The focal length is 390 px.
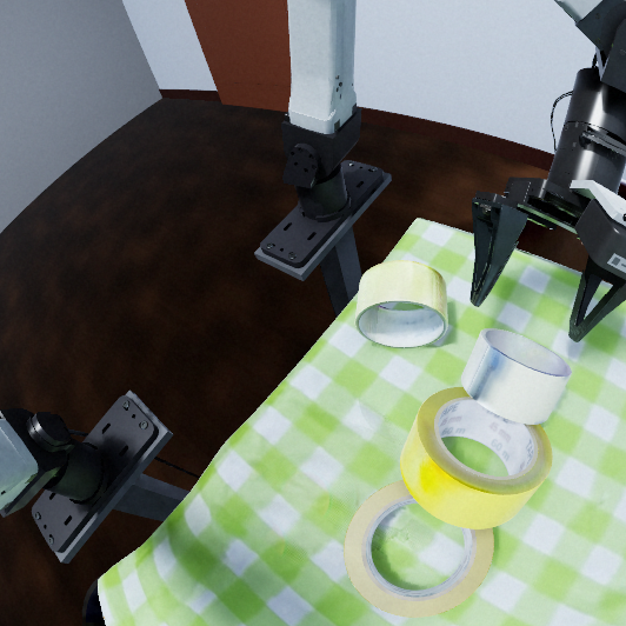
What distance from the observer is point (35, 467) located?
0.752 feet

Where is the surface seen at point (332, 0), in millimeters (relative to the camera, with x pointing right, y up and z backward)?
(13, 248, -240)

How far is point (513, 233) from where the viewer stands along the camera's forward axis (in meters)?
0.226

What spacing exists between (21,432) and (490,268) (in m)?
0.377

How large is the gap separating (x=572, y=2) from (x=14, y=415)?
1.636ft

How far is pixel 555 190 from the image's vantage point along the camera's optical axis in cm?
21.0

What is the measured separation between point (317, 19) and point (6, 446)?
412mm

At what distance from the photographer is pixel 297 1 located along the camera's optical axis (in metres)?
0.252

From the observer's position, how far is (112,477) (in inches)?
13.60

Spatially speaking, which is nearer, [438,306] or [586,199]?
[586,199]

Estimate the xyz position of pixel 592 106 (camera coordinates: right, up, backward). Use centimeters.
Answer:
(19.7, 14.3, -19.7)

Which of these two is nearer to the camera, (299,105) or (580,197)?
(580,197)

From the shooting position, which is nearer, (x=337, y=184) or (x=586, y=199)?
(x=586, y=199)

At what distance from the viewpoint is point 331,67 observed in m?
0.299

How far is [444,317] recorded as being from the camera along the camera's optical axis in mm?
317

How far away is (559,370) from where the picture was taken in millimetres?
279
